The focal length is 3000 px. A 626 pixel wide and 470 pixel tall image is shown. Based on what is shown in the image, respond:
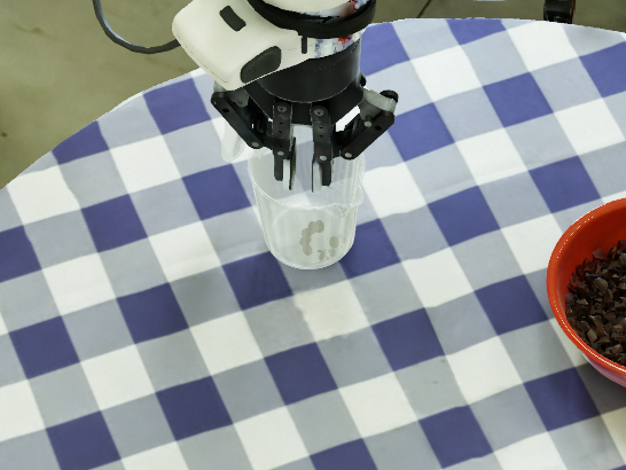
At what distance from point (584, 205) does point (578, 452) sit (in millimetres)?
216

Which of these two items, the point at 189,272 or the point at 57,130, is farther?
the point at 57,130

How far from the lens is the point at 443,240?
2190 mm

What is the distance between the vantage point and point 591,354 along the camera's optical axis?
2.060 m

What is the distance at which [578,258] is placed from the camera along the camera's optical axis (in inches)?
84.19

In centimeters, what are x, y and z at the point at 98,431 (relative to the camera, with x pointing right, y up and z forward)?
(-14.9, -13.7, 208.9)

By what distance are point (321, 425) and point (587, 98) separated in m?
0.359

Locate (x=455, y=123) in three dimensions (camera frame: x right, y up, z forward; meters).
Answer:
(0.108, 0.084, 2.256)

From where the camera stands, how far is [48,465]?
6.798 ft

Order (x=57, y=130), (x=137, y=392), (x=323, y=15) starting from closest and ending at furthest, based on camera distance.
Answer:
(x=323, y=15)
(x=137, y=392)
(x=57, y=130)

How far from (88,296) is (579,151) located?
0.385 m

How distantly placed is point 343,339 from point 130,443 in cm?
17.2

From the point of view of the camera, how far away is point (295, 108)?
204.8cm

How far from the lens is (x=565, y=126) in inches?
88.75

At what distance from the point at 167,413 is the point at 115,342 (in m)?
0.072

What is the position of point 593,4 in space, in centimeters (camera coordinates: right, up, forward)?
(31.1, 25.6, 331.6)

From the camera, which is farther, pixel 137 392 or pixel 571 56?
pixel 571 56

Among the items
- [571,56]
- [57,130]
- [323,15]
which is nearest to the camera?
[323,15]

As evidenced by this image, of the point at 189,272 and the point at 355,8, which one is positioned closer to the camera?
the point at 355,8

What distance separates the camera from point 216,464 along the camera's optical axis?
2.073 m

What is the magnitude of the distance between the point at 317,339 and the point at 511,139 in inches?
9.24

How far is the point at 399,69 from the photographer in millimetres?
2287

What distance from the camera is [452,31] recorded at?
7.577ft
